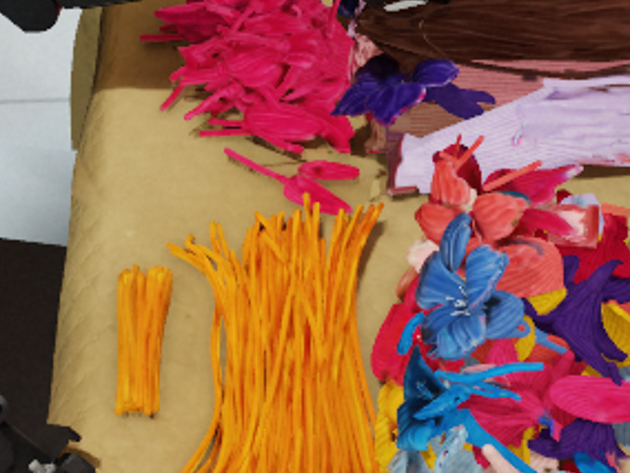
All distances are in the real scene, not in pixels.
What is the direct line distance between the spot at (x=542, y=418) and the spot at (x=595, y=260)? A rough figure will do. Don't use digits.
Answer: Eighteen centimetres
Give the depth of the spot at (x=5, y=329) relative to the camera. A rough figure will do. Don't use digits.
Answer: One hundred fifty-five centimetres
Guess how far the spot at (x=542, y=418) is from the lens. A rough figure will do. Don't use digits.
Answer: Eighty centimetres
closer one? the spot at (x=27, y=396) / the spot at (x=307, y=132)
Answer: The spot at (x=307, y=132)
